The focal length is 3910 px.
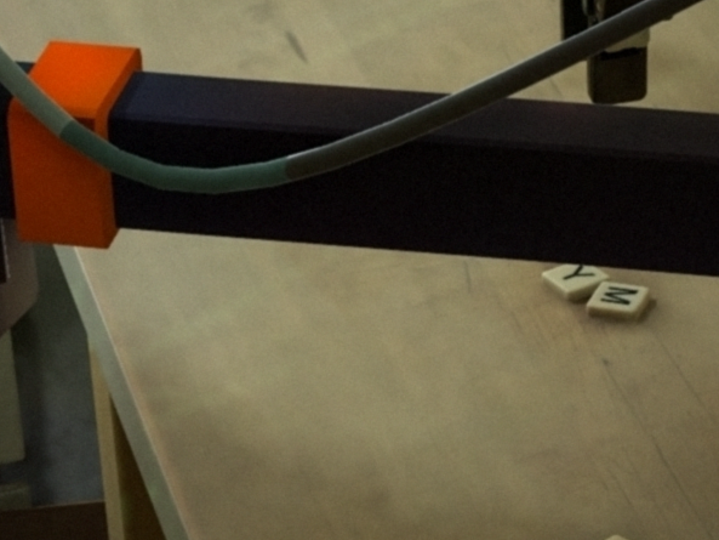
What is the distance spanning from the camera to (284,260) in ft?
4.792

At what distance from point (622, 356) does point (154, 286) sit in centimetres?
18.2

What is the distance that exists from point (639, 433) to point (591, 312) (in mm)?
82

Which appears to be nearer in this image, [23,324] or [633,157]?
[633,157]

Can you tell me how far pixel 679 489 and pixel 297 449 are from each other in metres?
0.134

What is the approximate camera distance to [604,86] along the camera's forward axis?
1469 mm

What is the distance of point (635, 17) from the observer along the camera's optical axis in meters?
0.625

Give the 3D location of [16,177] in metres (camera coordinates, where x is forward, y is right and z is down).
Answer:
(0.688, -0.060, -0.016)

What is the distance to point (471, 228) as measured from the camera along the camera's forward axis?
2.237ft

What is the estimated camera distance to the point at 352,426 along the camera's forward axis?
1353mm

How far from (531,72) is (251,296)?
2.647 feet

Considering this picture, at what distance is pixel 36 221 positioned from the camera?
0.692 metres

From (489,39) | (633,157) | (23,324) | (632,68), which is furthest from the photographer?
(23,324)

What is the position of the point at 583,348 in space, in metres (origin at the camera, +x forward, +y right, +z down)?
(1.390, 0.080, 0.028)

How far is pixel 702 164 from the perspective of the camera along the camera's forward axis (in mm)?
667

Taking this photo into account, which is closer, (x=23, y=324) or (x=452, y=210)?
(x=452, y=210)

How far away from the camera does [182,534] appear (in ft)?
4.298

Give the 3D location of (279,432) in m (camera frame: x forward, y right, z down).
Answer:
(1.352, -0.028, 0.056)

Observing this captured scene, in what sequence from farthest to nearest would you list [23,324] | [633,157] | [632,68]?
[23,324] > [632,68] > [633,157]

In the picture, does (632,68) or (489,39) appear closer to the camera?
(632,68)

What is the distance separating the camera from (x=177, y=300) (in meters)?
1.439

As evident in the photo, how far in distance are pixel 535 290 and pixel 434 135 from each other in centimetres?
75.4

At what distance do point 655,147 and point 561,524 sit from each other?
0.629 meters
